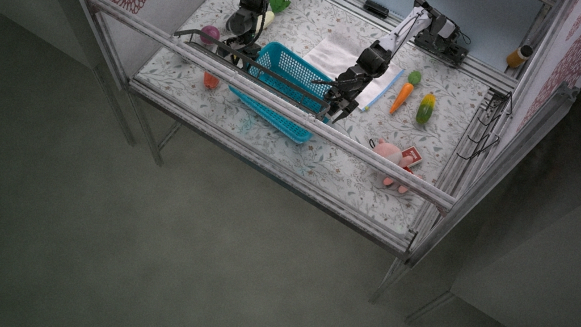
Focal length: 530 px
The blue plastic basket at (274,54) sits 192 centimetres from the camera.
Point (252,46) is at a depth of 177 centimetres.
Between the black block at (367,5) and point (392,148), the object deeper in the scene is the black block at (367,5).
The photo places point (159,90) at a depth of 192 centimetres.
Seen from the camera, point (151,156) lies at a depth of 263 centimetres.
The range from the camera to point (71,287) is 234 centimetres.
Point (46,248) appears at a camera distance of 241 centimetres.
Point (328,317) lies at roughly 234 centimetres from the camera.
